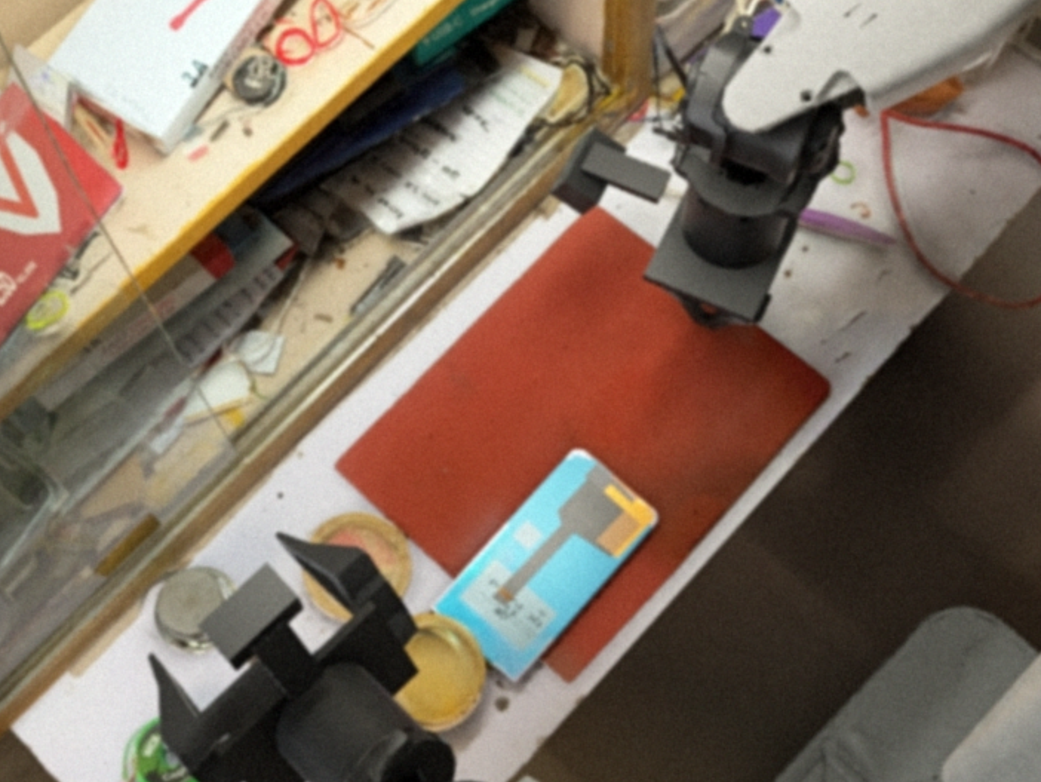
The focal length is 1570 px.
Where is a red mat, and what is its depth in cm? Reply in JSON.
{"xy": [493, 448], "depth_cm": 98.6}
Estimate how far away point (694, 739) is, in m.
1.561
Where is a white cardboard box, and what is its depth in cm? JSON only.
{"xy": [156, 21], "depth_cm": 84.2}
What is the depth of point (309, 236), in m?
1.037
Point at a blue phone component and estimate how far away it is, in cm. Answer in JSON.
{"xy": [500, 597], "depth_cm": 93.5}
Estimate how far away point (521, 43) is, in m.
1.090
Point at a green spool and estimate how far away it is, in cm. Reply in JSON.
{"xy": [147, 753], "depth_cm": 91.0}
